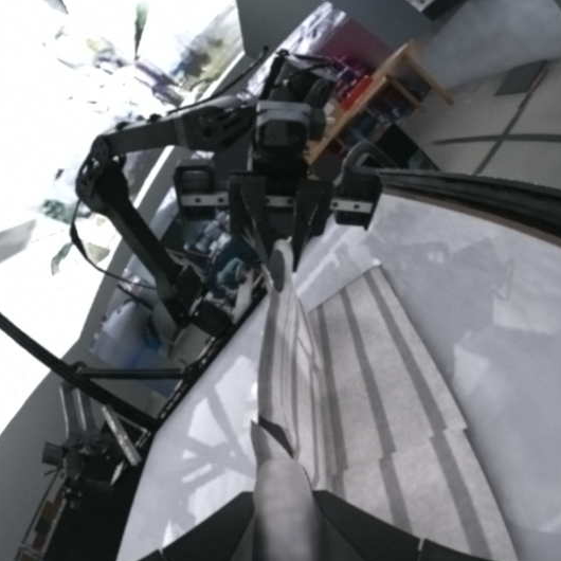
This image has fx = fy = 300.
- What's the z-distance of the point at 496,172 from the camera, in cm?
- Its depth is about 126.9cm.
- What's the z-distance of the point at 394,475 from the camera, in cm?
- Its depth is about 10.6cm.
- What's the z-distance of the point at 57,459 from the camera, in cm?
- Its depth is about 58.5cm.
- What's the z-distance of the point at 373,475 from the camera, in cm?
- Its depth is about 11.2cm.
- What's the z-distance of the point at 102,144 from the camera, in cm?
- Its depth is about 34.3cm.
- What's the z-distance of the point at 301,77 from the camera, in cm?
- Its depth is about 23.9cm.
